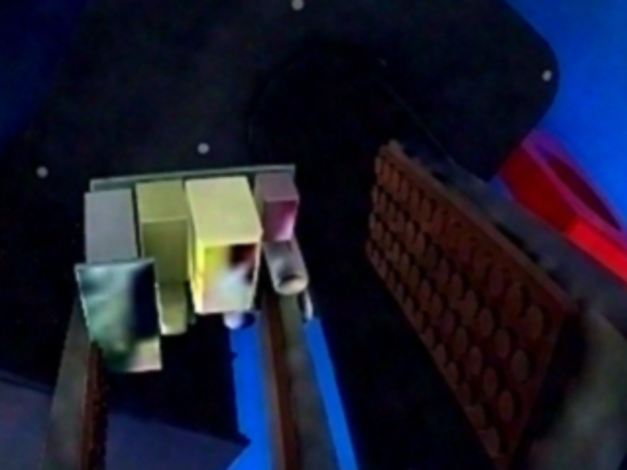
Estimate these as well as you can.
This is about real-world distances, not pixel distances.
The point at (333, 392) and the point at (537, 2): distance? 1044 millimetres
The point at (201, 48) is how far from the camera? 598 millimetres
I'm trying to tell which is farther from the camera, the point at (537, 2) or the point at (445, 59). the point at (537, 2)
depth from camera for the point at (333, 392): 1513 millimetres
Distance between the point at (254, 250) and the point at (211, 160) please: 556 millimetres
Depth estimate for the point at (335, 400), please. 1533 millimetres
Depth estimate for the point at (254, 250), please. 133 millimetres
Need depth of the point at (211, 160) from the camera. 673 millimetres
